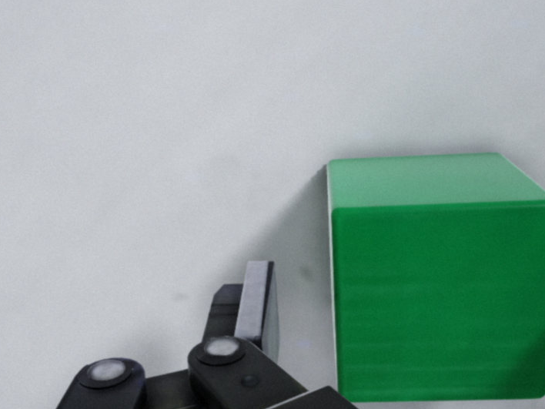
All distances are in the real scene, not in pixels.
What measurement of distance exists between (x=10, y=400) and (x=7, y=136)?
91 millimetres

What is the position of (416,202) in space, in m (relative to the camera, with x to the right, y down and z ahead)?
(0.032, 0.000, 0.148)

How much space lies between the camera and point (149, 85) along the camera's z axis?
0.628ft

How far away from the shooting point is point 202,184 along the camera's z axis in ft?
0.654

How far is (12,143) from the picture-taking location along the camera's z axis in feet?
0.652

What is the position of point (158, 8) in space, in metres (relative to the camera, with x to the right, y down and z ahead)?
(-0.031, -0.054, 0.185)

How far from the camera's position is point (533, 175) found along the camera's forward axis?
0.193 metres

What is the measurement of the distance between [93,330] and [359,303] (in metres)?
0.101

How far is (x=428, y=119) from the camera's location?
0.190 m

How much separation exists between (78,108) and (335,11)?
0.257ft

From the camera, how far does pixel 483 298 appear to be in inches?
5.94

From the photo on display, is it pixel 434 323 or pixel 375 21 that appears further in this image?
pixel 375 21

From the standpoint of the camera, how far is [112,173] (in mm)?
200

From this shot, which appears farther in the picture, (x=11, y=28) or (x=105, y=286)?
(x=105, y=286)

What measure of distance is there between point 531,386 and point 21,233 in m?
0.151

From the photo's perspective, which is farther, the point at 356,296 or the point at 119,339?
the point at 119,339

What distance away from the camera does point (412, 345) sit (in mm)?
155
